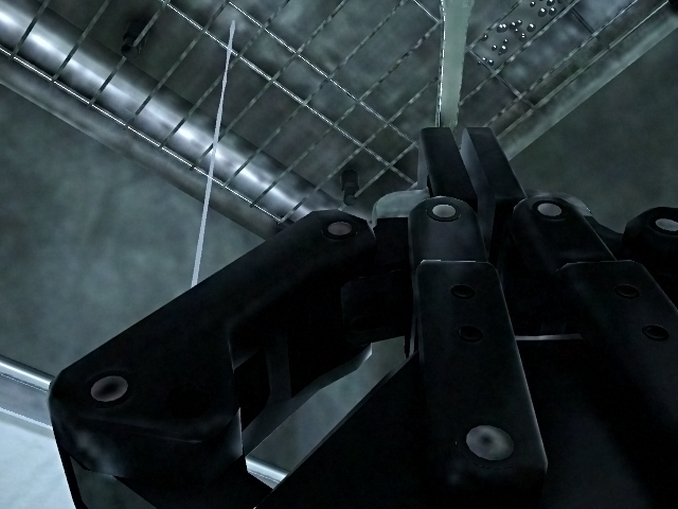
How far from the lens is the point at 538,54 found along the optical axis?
497 mm

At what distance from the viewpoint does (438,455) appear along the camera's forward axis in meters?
0.07

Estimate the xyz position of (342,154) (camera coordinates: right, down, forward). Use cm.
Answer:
(0.3, -7.7, 55.4)

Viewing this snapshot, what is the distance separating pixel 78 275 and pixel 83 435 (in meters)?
0.36

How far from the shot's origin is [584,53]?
1.592ft

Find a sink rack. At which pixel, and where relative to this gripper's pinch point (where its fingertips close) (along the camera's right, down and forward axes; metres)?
[135, 27], offset (-0.158, -0.126, 0.295)

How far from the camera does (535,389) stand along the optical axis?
9.1cm

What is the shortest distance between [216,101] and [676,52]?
30.3 cm

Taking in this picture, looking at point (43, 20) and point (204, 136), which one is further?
point (204, 136)

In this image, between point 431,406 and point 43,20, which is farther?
point 43,20

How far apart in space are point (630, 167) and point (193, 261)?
28.4 centimetres

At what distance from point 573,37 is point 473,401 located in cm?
46.0

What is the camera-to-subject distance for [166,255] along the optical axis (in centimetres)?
47.5

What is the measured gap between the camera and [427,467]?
0.262 ft

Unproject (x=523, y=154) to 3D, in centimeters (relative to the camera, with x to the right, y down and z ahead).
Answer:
(12.9, -7.0, 50.3)

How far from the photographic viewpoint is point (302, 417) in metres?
0.48

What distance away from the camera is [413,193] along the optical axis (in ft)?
0.46
